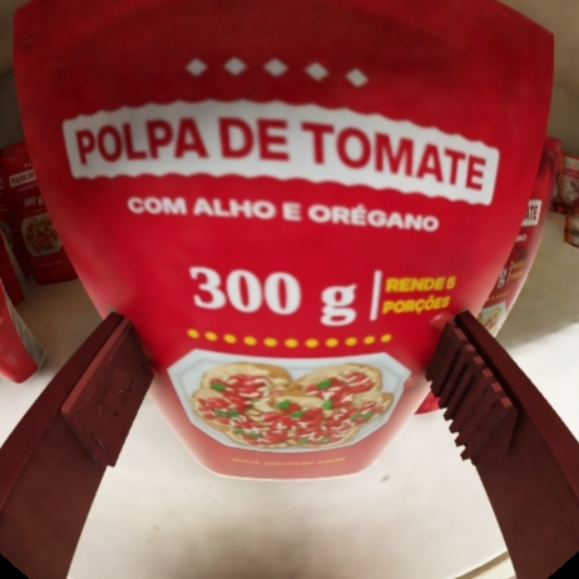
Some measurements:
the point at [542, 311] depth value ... 23.3 centimetres
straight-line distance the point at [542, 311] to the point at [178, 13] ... 36.7 centimetres
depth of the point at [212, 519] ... 11.2 centimetres
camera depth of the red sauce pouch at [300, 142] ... 4.0 centimetres
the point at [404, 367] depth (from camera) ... 6.8 centimetres
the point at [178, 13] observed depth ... 2.8 centimetres
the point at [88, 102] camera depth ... 3.5 centimetres
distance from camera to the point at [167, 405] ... 8.1 centimetres
